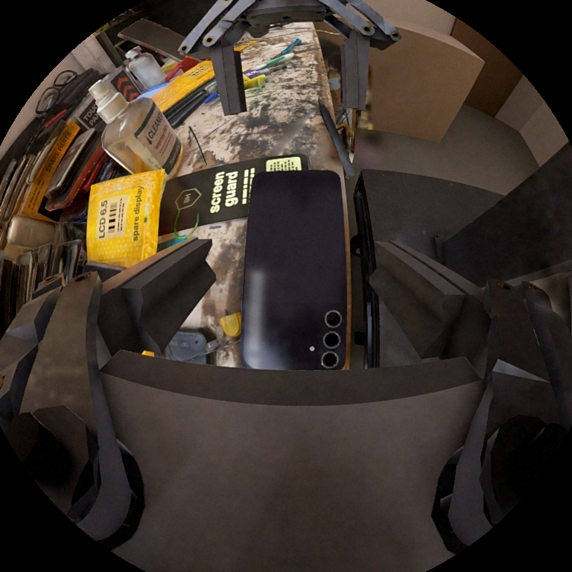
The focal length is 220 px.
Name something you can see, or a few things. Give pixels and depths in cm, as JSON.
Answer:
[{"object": "cleaner bottle", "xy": [135, 140], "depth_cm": 12.9}, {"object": "dark phone", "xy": [312, 274], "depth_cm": 15.0}]

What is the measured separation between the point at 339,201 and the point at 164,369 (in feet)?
0.534

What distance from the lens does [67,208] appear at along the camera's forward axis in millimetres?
163

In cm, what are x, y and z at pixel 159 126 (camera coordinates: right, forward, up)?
(-12.1, 14.6, 15.2)

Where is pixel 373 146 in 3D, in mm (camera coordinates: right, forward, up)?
(491, 991, 784)

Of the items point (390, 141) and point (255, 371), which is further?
point (390, 141)

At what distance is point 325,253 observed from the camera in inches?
5.95

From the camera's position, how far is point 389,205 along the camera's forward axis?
0.487m

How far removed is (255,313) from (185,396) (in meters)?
0.131

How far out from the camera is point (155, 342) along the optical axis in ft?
0.175

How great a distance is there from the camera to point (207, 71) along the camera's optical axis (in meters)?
0.203

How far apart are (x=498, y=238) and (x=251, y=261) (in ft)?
1.347

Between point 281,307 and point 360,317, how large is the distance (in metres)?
0.768

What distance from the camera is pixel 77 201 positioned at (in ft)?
0.529

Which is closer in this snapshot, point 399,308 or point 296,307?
point 399,308

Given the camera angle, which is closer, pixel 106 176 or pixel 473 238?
pixel 106 176

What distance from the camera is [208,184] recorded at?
0.603ft

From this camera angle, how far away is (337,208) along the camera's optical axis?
15.5cm
